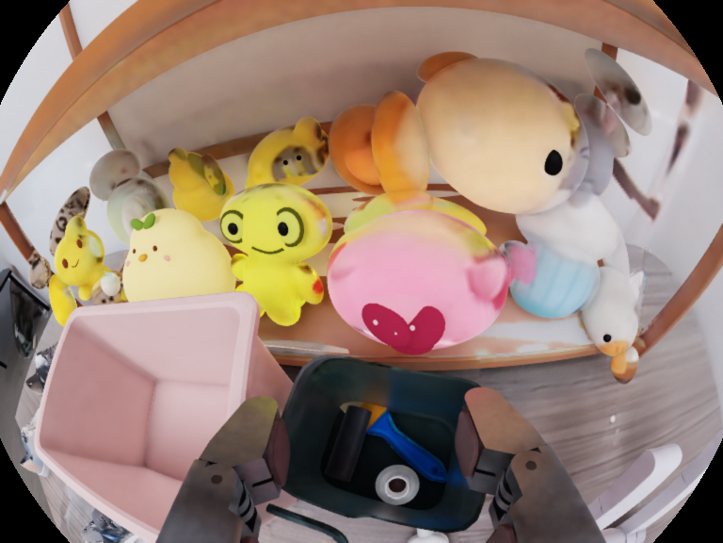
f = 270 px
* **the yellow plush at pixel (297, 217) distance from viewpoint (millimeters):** 266
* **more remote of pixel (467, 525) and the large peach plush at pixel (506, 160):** large peach plush at pixel (506, 160)
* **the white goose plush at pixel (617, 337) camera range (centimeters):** 21.5
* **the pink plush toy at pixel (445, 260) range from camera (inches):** 8.1
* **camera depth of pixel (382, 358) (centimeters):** 29.3
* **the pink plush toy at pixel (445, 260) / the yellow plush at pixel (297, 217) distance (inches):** 5.9
